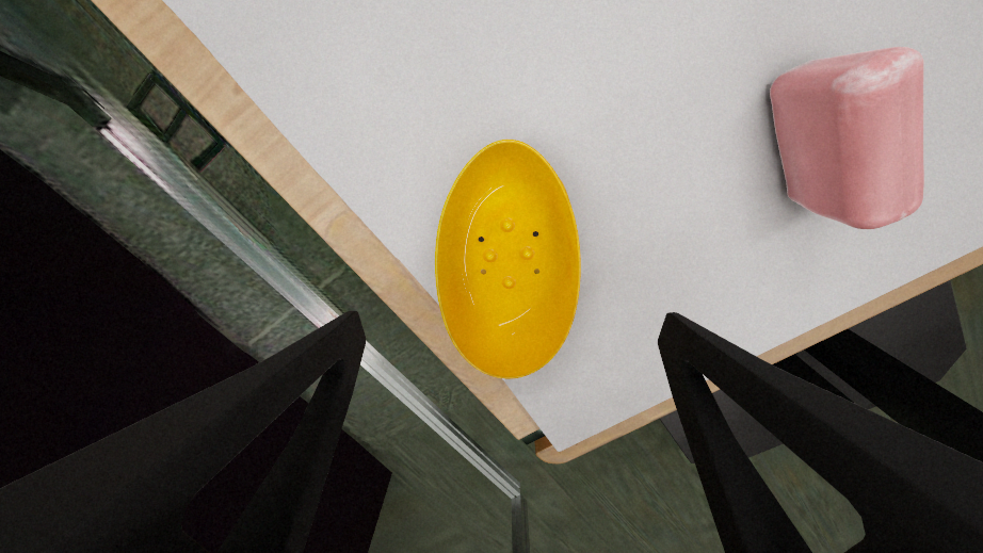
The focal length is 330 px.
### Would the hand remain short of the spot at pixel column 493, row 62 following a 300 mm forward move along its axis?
No.

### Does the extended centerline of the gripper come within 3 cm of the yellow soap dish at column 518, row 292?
No.

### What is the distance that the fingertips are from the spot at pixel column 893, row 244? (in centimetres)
Roughly 27.7 cm.

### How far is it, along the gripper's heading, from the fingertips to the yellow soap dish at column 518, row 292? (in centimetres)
Approx. 8.2 cm.

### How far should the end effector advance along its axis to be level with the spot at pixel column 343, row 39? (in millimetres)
129 mm forward.

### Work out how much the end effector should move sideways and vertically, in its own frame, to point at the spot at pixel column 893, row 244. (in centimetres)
25.2 cm right, 3.3 cm down.

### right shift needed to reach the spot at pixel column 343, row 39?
No.

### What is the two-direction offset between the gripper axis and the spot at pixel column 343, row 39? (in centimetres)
8.9 cm left, 8.0 cm up.

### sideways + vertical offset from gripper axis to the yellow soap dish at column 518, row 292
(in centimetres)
0.7 cm right, 5.3 cm down.

